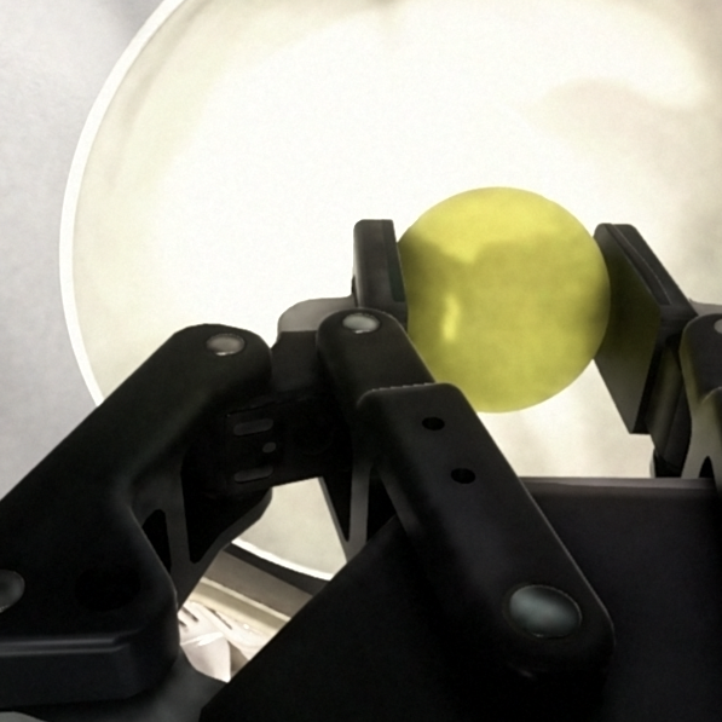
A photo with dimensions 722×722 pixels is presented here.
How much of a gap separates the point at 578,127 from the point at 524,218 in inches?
4.42

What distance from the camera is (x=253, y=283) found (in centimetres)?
26.4

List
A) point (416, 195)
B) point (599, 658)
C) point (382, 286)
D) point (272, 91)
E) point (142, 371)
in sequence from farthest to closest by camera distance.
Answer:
1. point (416, 195)
2. point (272, 91)
3. point (382, 286)
4. point (142, 371)
5. point (599, 658)

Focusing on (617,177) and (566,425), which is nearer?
(617,177)

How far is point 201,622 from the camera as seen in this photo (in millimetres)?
353

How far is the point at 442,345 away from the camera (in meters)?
0.149

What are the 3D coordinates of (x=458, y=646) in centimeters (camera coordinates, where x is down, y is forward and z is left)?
(2.5, 7.9, -0.9)

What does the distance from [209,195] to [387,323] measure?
13.4 centimetres

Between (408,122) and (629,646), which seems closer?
(629,646)

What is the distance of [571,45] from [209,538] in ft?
0.553

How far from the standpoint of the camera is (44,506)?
90mm

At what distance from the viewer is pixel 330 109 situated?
24.6 cm

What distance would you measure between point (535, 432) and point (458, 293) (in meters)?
0.139

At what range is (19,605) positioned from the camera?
7.9 cm

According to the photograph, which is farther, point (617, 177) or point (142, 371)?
point (617, 177)

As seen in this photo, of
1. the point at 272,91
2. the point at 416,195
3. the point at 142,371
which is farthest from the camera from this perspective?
the point at 416,195

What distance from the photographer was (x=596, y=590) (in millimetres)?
87

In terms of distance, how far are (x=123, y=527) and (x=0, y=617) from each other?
1.4 centimetres

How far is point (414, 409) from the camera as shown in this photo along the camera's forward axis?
0.329 feet

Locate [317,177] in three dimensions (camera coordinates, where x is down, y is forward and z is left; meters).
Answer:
(-0.051, 0.257, 0.012)

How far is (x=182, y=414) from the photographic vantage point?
0.105 m

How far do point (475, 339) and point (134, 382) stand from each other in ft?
0.193

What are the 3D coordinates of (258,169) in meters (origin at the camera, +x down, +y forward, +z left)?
(-0.052, 0.249, 0.028)
